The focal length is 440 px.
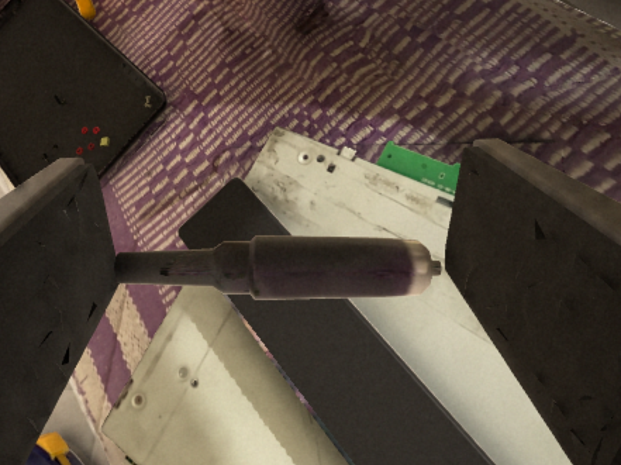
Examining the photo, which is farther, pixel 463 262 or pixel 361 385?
pixel 361 385

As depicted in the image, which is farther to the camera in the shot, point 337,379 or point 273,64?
point 273,64

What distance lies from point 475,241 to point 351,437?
0.351ft

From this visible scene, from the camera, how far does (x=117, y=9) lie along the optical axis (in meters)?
0.327

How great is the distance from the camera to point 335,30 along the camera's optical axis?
0.275 meters

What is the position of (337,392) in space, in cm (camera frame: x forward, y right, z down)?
(15.7, 0.9, 5.6)

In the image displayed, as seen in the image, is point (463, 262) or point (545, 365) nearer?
point (545, 365)

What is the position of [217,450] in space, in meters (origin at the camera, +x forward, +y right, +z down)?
(0.177, -0.038, 0.089)

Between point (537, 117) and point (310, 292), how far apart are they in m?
0.201

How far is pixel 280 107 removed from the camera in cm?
27.0

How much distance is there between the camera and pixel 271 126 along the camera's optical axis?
0.268 m

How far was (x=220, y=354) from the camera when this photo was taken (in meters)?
0.188

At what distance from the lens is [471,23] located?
0.255 metres

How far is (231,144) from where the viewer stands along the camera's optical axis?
27.1 centimetres

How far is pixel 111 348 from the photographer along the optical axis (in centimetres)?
25.3

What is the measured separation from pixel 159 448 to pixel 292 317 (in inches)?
3.31
